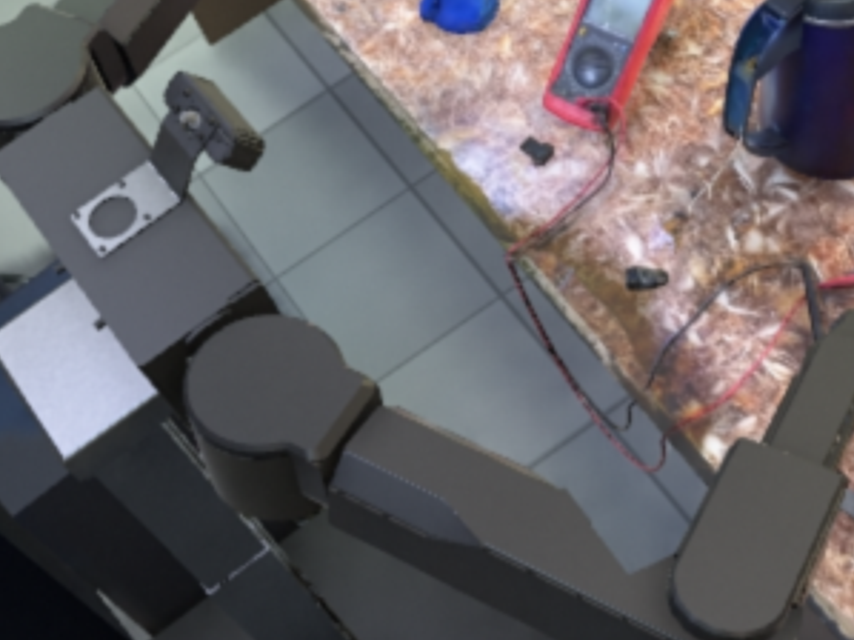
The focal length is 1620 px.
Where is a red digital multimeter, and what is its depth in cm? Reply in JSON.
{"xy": [618, 24], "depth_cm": 164.4}
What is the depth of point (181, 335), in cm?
119.9
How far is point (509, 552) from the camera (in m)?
1.09
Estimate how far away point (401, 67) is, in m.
1.78
